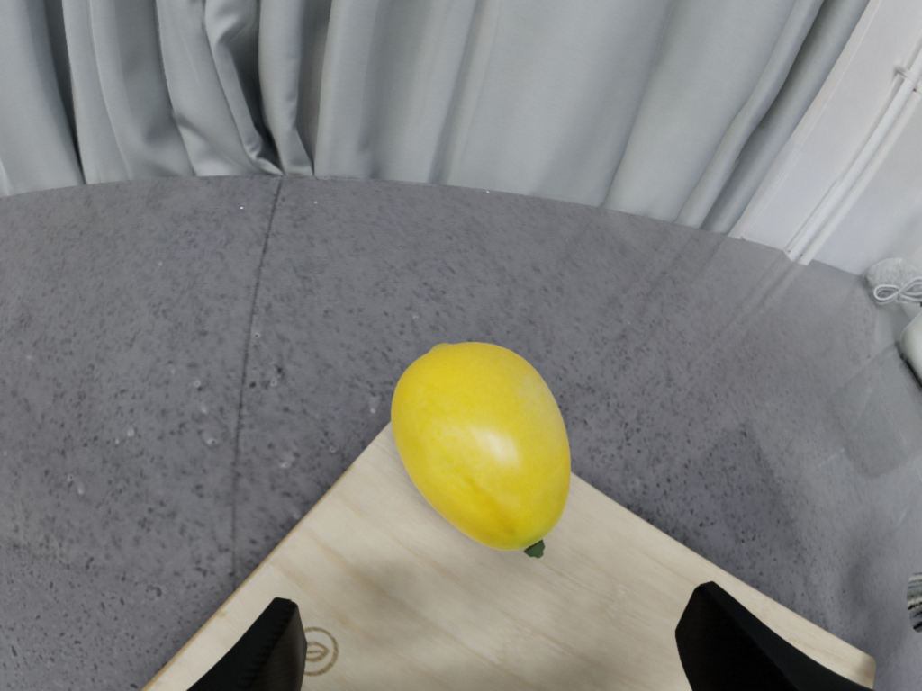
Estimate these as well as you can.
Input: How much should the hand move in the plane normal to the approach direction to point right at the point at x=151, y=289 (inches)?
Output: Left by 8.2 in / up by 2.4 in.
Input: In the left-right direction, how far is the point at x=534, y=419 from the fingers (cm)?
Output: Right by 1.5 cm.
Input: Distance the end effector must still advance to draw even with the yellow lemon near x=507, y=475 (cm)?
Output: Approx. 5.1 cm.
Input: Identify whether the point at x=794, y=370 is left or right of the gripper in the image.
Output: Right.
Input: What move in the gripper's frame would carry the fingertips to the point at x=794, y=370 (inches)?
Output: Right by 12.5 in / down by 1.1 in / forward by 10.1 in.
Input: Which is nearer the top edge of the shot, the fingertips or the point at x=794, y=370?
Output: The point at x=794, y=370.
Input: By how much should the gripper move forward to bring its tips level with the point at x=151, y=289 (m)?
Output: Approx. 0.165 m.
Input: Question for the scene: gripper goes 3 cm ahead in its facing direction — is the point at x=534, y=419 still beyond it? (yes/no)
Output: Yes.
